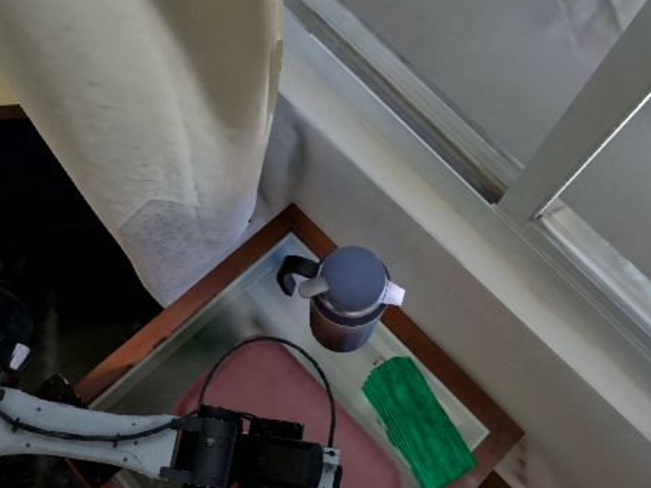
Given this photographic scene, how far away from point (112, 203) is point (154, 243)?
15.6cm

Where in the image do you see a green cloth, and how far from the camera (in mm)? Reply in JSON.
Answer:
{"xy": [417, 435], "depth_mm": 1010}

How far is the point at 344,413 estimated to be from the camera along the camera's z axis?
1.024 meters

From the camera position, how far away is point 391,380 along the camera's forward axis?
3.402ft

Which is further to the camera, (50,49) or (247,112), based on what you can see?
(247,112)

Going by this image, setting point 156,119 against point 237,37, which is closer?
point 237,37

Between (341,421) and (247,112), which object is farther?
(341,421)

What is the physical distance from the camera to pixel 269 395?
99.6 centimetres

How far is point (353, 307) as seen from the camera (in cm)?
81.1

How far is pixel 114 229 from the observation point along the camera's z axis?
770 millimetres

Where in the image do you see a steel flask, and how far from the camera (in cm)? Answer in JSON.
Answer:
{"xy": [333, 337], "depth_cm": 95.1}

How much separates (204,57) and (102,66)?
8.9 centimetres

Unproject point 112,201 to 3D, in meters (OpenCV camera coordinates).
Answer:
(-0.251, -0.049, 0.701)

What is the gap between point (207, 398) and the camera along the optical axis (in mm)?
992

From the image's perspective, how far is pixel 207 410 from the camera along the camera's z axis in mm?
635

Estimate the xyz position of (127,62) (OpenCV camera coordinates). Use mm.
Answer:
(-169, -155, 513)

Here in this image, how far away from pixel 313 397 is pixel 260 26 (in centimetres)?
66.1

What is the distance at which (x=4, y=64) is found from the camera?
48.0 cm

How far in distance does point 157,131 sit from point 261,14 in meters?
0.187
